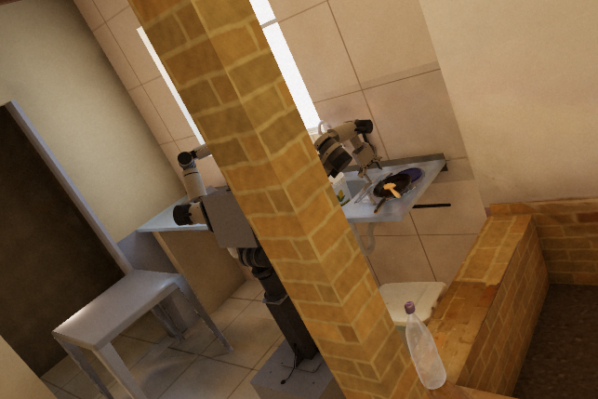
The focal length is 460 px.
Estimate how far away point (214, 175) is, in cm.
357.7
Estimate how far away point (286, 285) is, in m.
1.312
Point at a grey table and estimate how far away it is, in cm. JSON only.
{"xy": [145, 289], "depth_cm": 304.7}
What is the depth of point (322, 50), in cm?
242.8
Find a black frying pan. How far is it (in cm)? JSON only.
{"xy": [400, 179], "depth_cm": 235.1}
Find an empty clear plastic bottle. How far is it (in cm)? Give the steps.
Location: (424, 340)
Opposite edges: (411, 355), (436, 346)
Size in the image = sqrt((436 - 411)^2 + (355 - 346)^2) = 27 px
Actual size: about 9.0 cm
Distance from the camera = focal length * actual size / size in the image = 460 * 9.0 / 27 = 153.3 cm
